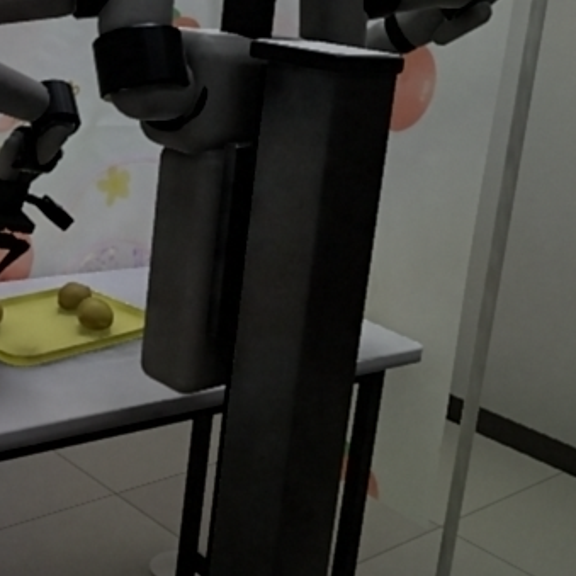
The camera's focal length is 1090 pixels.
<question>Checking: how far is point (39, 158) from my camera right now? Report lengths in metres. Tell me briefly.</question>
<answer>Around 1.34 m.</answer>
<question>Compare the depth of point (152, 420) and point (267, 525). Which is farther? Tell me briefly.</question>
<answer>Probably point (152, 420).</answer>
<question>Which is farther away in this picture, point (221, 439) or point (85, 374)? Answer in a sentence.</question>
<answer>It's point (85, 374).</answer>
<question>Does point (199, 311) sit beyond the 1.8 m mark from the camera? True or false?</question>
<answer>False.</answer>
<question>Now find how far point (230, 197) is from point (267, 525). Report lengths in metres. Answer in a sentence.</question>
<answer>It's about 0.36 m.</answer>
<question>Point (230, 197) — depth? Report lengths in metres. Tell me briefly.</question>
<answer>Roughly 1.18 m.</answer>
